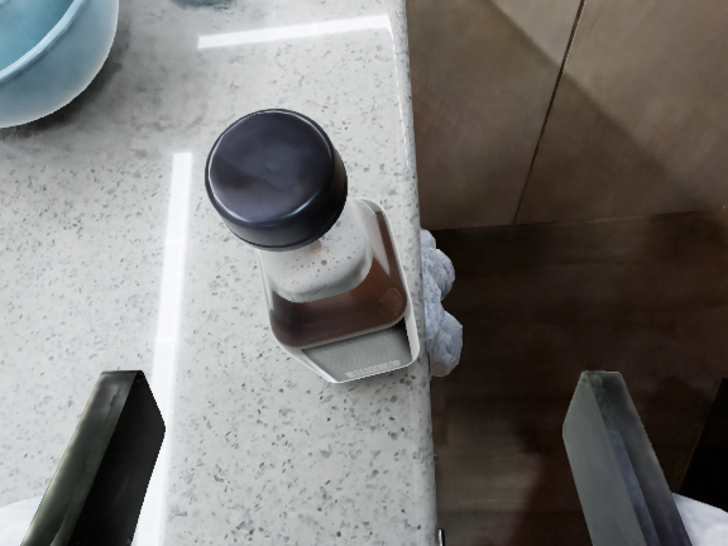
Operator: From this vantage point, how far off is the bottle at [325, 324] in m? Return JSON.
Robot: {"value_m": 0.232}
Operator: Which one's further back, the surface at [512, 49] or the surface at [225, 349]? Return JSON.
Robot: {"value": "surface at [512, 49]"}
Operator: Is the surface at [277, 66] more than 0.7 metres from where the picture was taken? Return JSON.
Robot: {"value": false}
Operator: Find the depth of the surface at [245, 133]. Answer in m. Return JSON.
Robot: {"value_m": 0.164}
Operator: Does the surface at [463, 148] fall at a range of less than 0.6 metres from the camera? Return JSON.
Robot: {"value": false}
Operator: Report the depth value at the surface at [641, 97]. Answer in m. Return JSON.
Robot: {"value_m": 0.757}
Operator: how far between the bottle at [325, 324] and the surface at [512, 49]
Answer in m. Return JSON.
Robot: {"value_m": 0.549}
